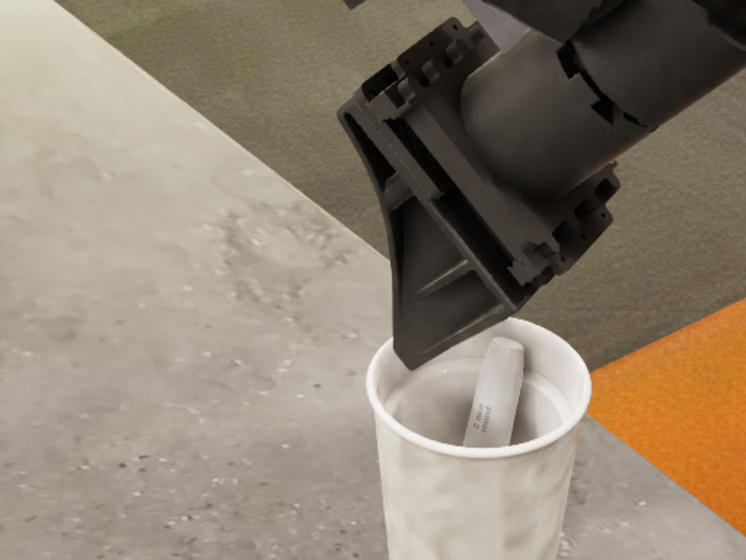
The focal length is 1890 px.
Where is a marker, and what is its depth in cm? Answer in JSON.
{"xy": [494, 422], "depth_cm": 79.8}
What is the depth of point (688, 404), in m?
2.52
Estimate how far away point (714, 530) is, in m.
0.91
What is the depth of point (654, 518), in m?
0.92
